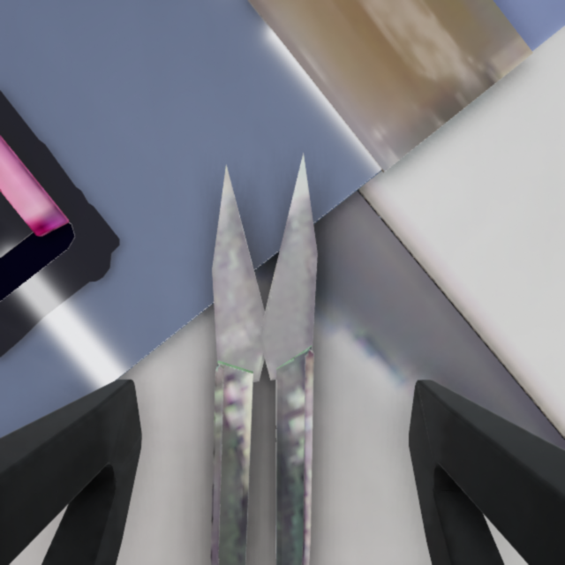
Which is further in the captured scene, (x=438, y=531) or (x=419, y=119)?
(x=419, y=119)

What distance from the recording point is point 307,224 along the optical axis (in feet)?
0.318

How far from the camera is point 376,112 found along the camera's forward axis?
0.332 feet

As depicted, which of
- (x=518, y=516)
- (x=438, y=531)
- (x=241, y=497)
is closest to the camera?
(x=518, y=516)

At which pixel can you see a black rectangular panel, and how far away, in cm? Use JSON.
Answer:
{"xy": [24, 263], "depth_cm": 10.1}

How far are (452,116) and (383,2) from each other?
26mm

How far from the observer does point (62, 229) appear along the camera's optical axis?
0.332ft

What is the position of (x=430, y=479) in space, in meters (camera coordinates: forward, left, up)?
(0.080, -0.023, -0.031)

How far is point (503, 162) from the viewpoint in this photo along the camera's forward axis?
0.105 metres

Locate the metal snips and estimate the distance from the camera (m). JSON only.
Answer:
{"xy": [290, 297], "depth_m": 0.097}

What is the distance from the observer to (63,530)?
0.074m

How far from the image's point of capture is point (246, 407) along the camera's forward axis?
0.097 m

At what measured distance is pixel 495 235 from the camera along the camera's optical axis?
4.15 inches

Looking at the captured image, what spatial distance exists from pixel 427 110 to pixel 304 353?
5.4 cm

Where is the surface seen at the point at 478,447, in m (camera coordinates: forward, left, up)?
(0.061, -0.024, -0.020)

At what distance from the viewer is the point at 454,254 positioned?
0.105 m

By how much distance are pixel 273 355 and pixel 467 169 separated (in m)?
0.055

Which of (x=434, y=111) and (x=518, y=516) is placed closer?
(x=518, y=516)

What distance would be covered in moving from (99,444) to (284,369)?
37mm
